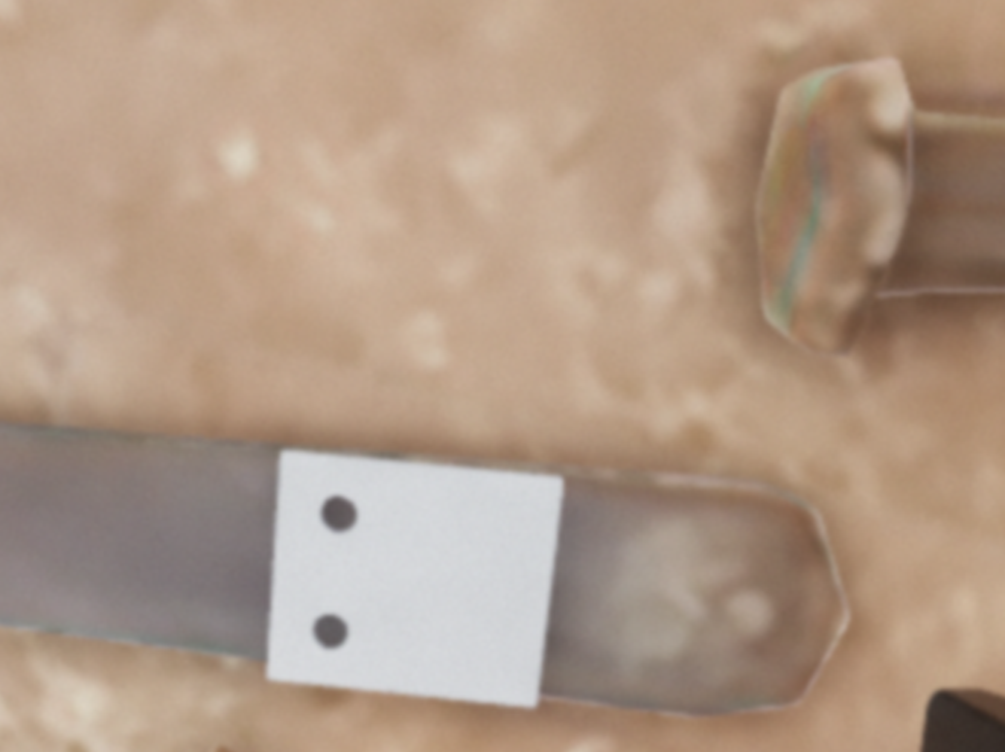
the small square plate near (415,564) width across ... 4.2 centimetres
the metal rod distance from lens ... 13.0 centimetres
